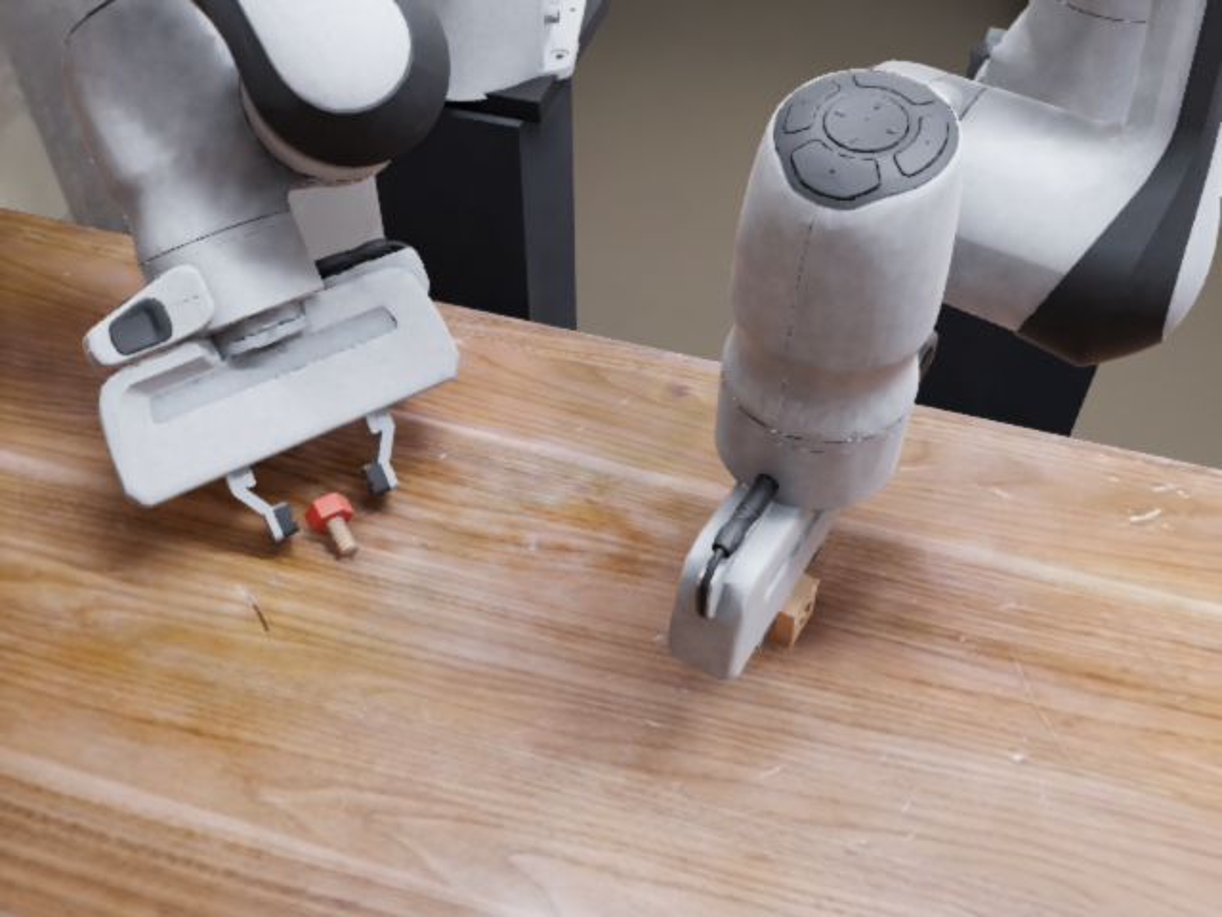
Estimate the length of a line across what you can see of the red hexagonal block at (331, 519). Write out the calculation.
True size ≈ 3.7 cm
Edge pixels: (320, 498), (349, 555)
Apparent size = √((349 - 320)² + (555 - 498)²) = 64 px
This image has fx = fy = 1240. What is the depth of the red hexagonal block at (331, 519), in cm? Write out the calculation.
Distance = focal length · true size / apparent size = 1240 · 3.7 / 64 = 71.7 cm
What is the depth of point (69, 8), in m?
1.29
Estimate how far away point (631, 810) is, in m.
0.61
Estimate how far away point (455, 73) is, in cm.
100.9
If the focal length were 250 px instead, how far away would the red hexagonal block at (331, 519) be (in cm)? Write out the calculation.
Distance = focal length · true size / apparent size = 250 · 3.7 / 64 = 14.5 cm
